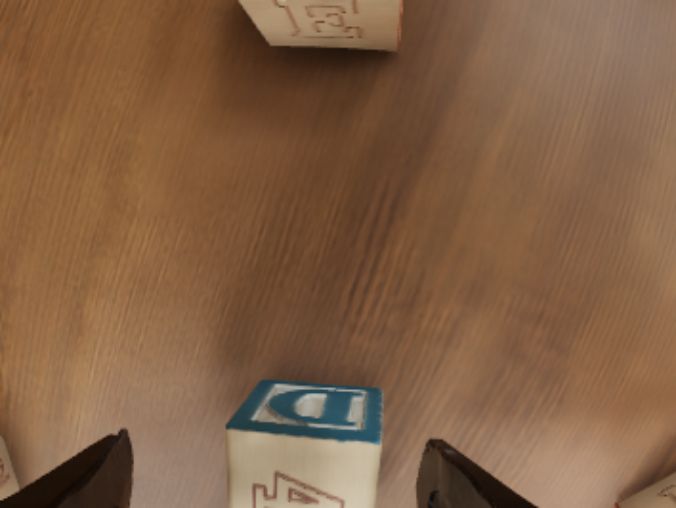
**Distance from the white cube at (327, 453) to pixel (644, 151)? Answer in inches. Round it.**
4 inches

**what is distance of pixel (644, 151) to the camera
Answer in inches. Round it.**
4 inches

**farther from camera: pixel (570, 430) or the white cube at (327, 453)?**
pixel (570, 430)

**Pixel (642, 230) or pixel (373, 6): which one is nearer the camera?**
pixel (373, 6)

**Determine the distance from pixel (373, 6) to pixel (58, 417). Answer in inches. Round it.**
5 inches

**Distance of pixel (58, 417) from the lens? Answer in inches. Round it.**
5 inches

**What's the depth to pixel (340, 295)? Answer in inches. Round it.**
4 inches

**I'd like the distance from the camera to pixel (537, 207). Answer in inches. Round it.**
4 inches

